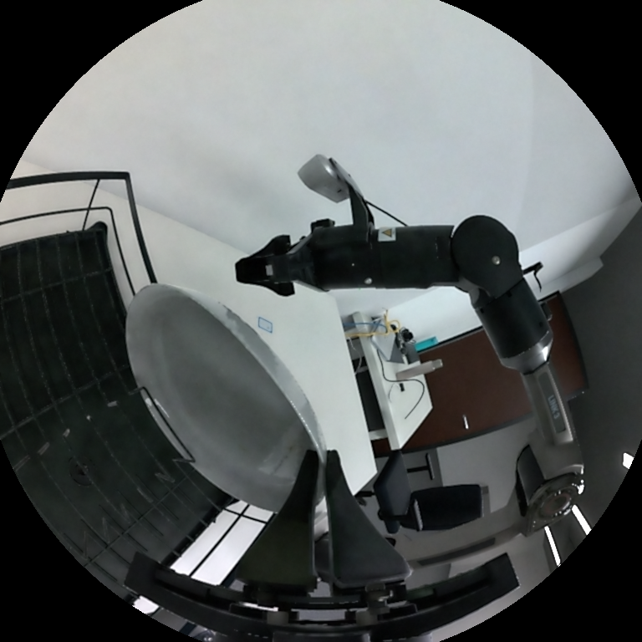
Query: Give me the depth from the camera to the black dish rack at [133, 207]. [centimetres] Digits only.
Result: 16.5
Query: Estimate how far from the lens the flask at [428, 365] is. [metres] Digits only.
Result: 1.001
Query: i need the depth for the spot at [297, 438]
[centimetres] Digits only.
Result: 11.9
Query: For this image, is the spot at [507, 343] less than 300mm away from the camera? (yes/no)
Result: yes
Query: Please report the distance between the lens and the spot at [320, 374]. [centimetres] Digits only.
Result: 56.8
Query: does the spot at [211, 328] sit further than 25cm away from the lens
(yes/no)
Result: no
